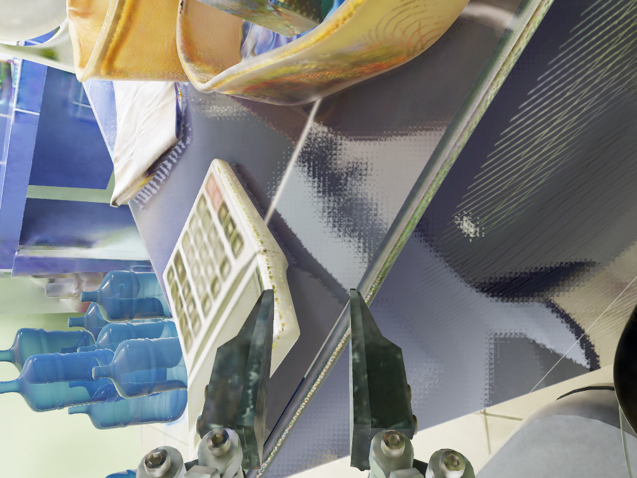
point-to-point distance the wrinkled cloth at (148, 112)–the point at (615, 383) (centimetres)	53
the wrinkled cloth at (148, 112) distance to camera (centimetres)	44
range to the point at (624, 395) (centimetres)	41
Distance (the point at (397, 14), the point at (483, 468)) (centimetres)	84
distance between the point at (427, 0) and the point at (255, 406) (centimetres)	15
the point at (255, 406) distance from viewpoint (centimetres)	11
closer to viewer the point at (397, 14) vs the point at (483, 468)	point at (397, 14)
